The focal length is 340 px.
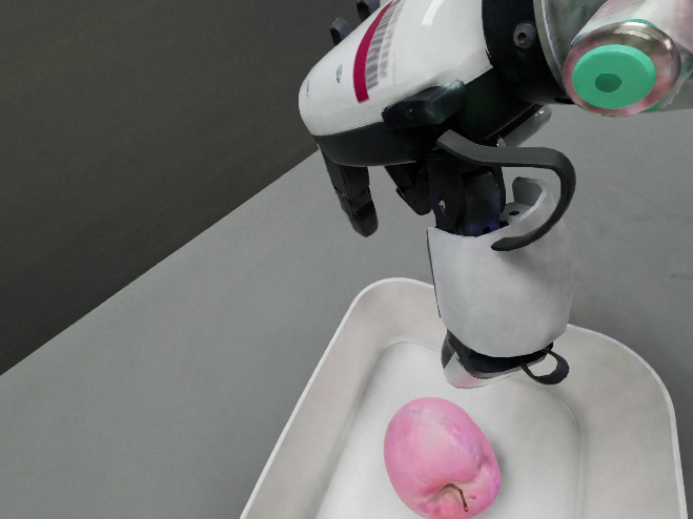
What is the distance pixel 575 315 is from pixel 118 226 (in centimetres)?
121.3

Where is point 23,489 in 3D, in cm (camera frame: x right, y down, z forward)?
(-30.8, 21.9, 31.6)

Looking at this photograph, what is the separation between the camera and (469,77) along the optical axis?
82mm

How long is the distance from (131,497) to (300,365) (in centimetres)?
18.4

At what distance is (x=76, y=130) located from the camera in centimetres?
86.9

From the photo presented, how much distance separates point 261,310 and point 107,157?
0.878 m

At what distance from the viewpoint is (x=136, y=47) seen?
0.872 m

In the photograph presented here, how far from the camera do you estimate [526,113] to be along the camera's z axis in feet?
0.482

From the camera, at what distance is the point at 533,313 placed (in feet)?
0.351

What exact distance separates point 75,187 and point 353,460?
3.521 feet

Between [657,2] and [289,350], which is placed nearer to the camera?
[657,2]

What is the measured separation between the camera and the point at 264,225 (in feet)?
1.639

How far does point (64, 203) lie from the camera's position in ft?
3.059

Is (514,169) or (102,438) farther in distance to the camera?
(514,169)

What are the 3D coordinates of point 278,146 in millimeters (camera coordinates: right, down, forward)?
(-276, -454, 1348)

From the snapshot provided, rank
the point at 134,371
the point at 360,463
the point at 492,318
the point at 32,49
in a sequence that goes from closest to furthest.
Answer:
the point at 492,318
the point at 360,463
the point at 134,371
the point at 32,49

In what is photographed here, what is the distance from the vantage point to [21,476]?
0.323m
